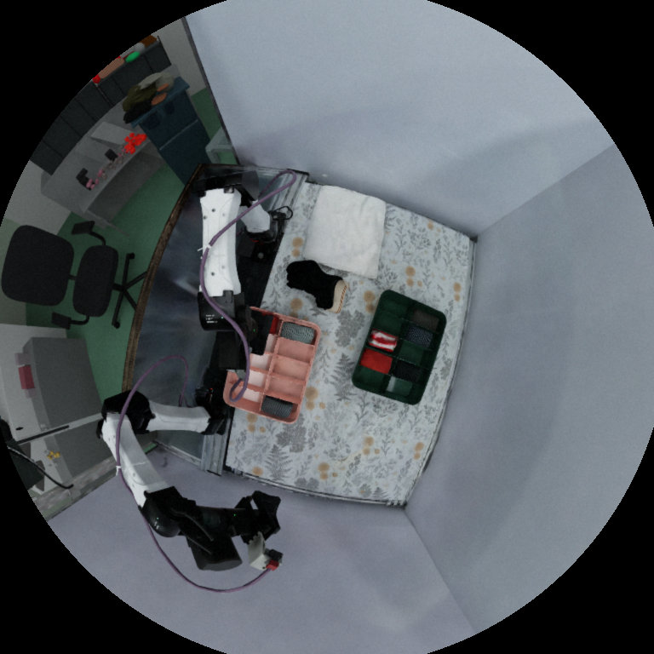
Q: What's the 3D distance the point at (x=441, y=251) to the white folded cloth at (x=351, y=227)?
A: 35.9 cm.
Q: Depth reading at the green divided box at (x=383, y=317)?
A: 76.4 cm.
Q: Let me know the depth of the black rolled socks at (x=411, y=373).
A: 69.7 cm.
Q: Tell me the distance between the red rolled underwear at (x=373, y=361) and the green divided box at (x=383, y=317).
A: 16.4 cm.
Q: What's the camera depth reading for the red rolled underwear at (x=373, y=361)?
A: 68.5 cm.
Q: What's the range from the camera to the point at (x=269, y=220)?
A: 60.5 cm.
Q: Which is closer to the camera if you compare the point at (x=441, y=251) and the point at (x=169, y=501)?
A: The point at (x=169, y=501).
